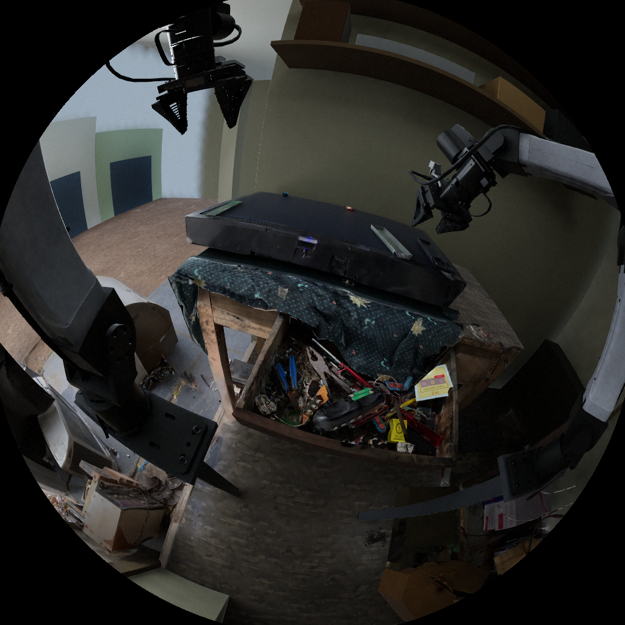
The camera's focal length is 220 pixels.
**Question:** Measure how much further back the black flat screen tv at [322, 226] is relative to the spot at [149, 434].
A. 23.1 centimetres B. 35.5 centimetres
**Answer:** B

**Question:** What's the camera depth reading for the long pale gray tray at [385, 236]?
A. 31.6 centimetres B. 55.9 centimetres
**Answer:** B

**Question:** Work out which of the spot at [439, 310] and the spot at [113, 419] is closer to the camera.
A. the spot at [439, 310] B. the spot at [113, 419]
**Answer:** B

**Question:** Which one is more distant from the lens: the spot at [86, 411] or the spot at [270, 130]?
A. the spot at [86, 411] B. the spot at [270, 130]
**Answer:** B

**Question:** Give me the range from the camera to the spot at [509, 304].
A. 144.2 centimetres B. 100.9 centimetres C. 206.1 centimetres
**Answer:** B

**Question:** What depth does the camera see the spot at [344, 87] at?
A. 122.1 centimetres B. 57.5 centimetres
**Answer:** B

